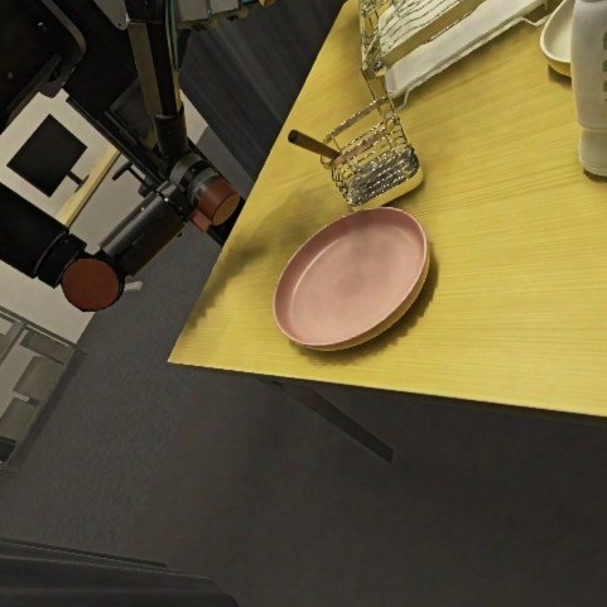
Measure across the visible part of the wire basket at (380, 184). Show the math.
Actual size ≈ 12.4 cm
Edge pixels: (349, 118), (392, 199)
Size in pixels = √((392 − 349)² + (199 − 118)²) = 92 px
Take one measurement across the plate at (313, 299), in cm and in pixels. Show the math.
Actual size ≈ 20.8 cm
Edge pixels: (291, 340), (415, 217)
Size in pixels = √((415 − 291)² + (340 − 217)²) = 175 px
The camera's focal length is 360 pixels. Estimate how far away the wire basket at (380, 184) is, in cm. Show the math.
Depth = focal length × actual size ÷ size in pixels = 360 × 12.4 ÷ 92 = 48.5 cm
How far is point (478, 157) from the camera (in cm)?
45.0
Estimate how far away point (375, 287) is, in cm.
44.4
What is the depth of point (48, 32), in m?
0.549
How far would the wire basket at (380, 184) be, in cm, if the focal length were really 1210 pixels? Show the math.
Depth = focal length × actual size ÷ size in pixels = 1210 × 12.4 ÷ 92 = 163.1 cm
